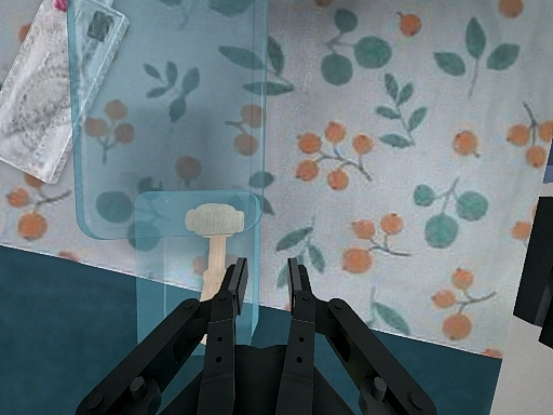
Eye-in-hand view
**Question:** The surface at (201, 402) and the surface at (464, 196): how much farther off is the second one? Answer in a sentence.
**Answer:** The surface at (464, 196) is 13.8 centimetres farther back.

**Question:** Checking: how far is the surface at (53, 259) from my camera right now? Tell me briefly.
**Answer:** 21.2 centimetres.

**Question:** How far is the surface at (23, 28) from where the picture was taken? Tell me briefly.
**Answer:** About 20.3 centimetres from the camera.

**Question:** How far is the surface at (469, 275) from me, looking through this camera? Answer in a sentence.
**Answer:** It's roughly 21.2 centimetres from the lens.

**Question:** what is distance of the surface at (428, 123) to the camera
Tell me briefly.
**Answer:** Looks like 20.7 centimetres.

**Question:** Quick one: depth of the surface at (504, 216)? Tell me briefly.
**Answer:** Around 21.0 centimetres.

